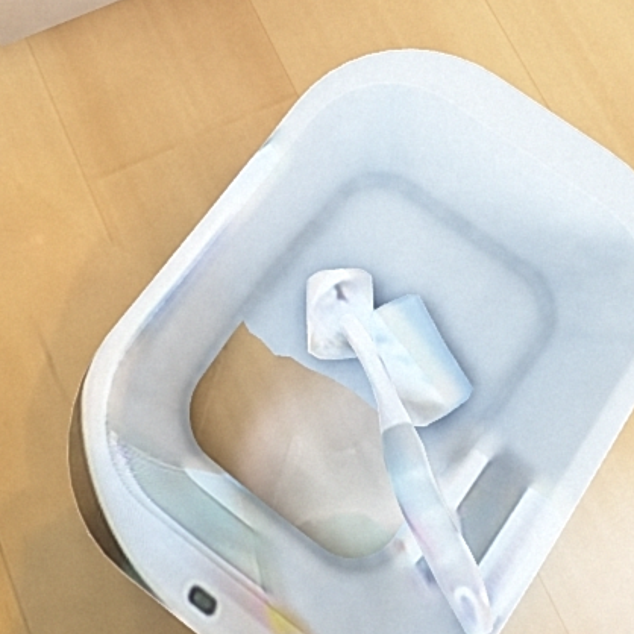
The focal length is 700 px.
Tell me how far into the scene the dish brush at [460, 574] sits, measured from the camera. In cm, please. Just the number.
38.7
How far away does point [502, 574] sit from the point where this was shot (cm)? Just the number.
39.8
What's the depth of point [396, 116] in this frame (cm)? Just the number.
47.5
